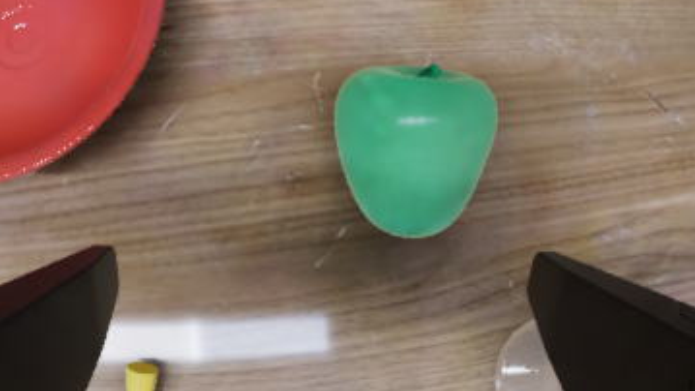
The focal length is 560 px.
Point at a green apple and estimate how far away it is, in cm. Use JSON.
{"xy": [407, 188], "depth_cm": 21.3}
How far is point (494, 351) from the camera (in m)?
0.261
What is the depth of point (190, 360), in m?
0.249
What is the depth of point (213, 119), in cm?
26.7
